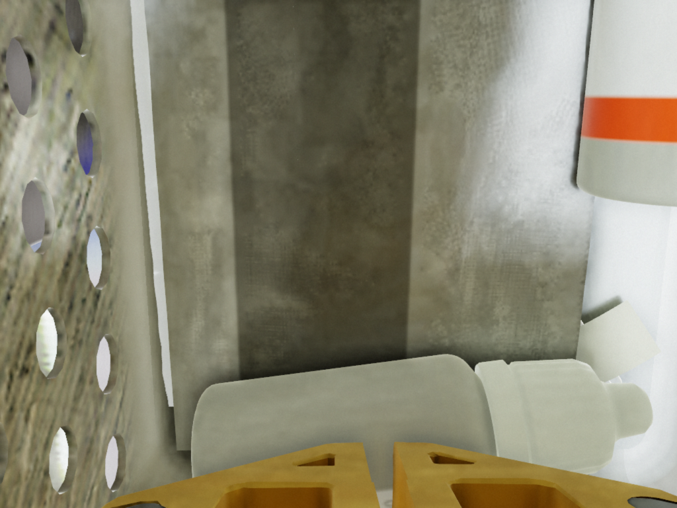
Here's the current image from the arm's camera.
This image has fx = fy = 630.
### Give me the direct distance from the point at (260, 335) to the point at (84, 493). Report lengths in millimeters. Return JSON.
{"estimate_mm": 36}

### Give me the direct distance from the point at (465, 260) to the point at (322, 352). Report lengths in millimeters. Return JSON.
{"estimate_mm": 29}

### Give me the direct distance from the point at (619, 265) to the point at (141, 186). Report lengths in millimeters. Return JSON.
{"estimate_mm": 84}

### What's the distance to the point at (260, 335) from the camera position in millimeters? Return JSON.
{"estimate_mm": 108}

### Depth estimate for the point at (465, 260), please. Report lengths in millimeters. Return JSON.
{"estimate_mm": 103}

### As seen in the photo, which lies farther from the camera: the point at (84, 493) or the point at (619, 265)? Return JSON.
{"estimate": "point at (619, 265)"}

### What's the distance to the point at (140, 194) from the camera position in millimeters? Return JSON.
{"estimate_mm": 105}

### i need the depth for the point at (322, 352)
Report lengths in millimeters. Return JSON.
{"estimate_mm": 108}

